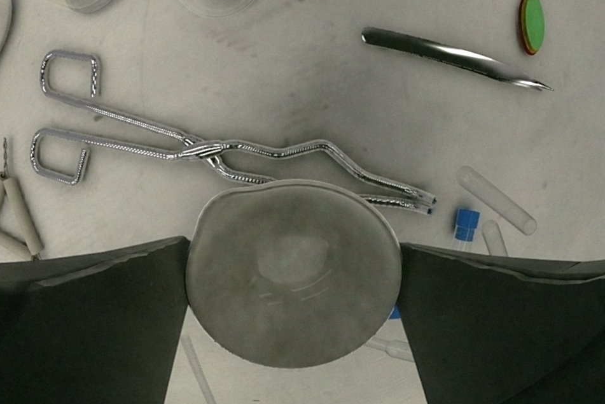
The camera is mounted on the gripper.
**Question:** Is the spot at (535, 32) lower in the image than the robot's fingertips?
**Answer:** nope

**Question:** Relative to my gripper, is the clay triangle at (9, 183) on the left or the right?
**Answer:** left

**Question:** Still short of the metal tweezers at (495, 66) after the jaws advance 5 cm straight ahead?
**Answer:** yep

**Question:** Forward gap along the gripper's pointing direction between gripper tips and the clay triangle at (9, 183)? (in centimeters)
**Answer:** around 4.9 cm

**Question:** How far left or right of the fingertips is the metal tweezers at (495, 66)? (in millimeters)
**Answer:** 109 mm right

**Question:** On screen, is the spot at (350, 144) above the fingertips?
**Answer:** yep

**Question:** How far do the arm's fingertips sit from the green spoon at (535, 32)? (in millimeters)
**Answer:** around 181 mm

